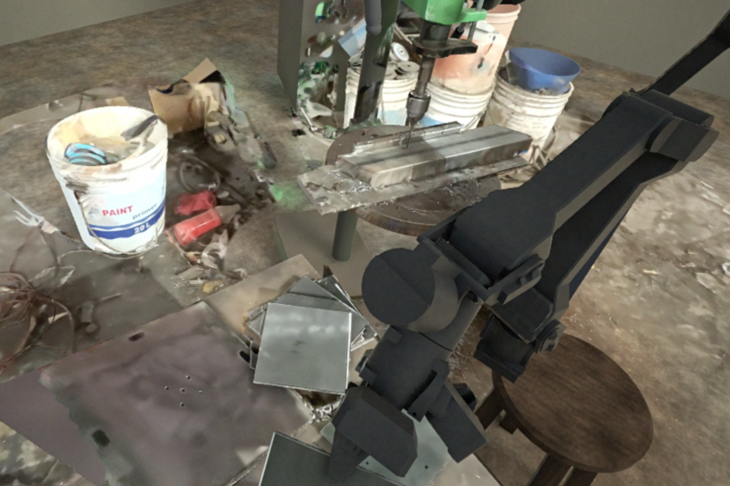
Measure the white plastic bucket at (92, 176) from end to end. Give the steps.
Actual span ≈ 47.9 cm
Opposite edges: (105, 107), (105, 253)
Apparent span = 253 - 107 = 146 px
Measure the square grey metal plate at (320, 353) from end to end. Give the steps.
Actual span ≈ 12.5 cm
Opposite edges: (260, 342), (350, 354)
Apparent span = √((350 - 260)² + (354 - 342)²) = 91 px
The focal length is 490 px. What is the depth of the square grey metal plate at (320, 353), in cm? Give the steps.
Depth = focal length × actual span / apparent span = 490 × 12.5 / 91 = 67.3 cm
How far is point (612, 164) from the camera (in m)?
0.419
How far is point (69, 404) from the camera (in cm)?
54.1
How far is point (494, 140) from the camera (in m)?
1.042
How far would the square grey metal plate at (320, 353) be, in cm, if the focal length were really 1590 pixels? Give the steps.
Depth = focal length × actual span / apparent span = 1590 × 12.5 / 91 = 218.4 cm
